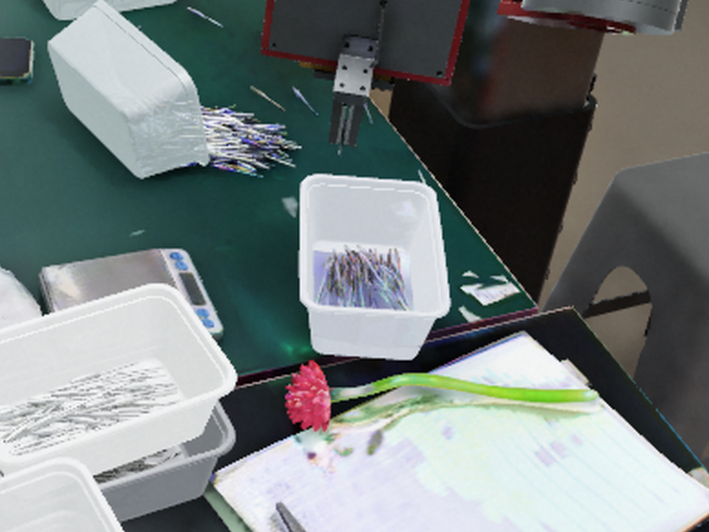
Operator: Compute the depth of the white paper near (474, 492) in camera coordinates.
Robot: I'd estimate 0.934 m.
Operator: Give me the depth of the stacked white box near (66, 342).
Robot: The camera is 0.871 m from the stacked white box near (66, 342).
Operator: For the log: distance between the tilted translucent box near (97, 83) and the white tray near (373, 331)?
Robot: Around 0.348 m.
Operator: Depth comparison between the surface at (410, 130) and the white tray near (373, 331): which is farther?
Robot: Probably the surface at (410, 130).
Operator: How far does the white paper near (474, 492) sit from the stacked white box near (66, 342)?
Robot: 0.313 m
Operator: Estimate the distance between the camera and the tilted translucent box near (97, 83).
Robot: It's 1.120 m away.
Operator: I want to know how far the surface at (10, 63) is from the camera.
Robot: Approximately 1.266 m.
